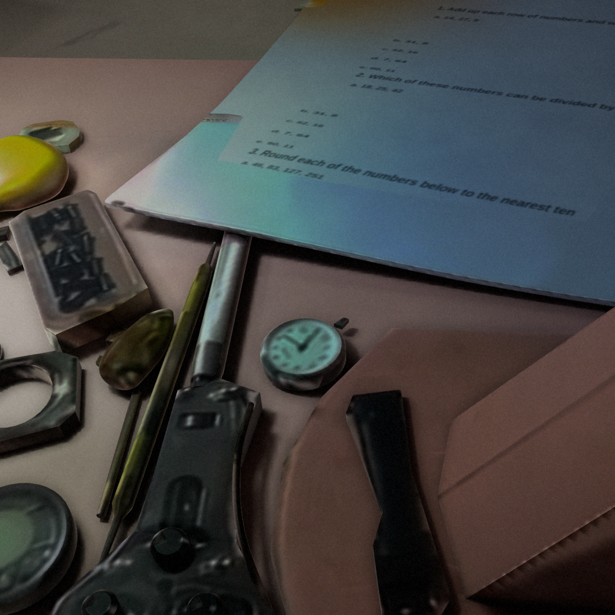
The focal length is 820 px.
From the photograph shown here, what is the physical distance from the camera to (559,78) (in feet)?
1.127

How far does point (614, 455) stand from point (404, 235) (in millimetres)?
125

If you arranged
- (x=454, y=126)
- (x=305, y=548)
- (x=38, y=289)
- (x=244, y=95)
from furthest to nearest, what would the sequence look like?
(x=244, y=95), (x=454, y=126), (x=38, y=289), (x=305, y=548)

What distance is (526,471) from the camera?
0.586 ft

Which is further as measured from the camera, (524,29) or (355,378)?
(524,29)

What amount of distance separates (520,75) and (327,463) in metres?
0.211

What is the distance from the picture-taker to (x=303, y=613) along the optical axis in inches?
7.21

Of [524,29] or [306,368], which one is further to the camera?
[524,29]

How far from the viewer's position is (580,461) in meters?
0.167

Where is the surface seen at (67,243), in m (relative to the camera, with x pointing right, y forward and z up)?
(-0.080, 0.273, 0.021)

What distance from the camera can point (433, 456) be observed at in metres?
0.211

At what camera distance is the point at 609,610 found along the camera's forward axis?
180 millimetres

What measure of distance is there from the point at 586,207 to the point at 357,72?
0.123 metres

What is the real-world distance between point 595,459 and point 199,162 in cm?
18.8

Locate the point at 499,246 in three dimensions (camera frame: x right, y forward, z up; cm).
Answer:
(6.2, 26.7, 2.0)

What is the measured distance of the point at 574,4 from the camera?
390 millimetres

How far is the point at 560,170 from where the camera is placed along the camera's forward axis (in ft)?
0.975
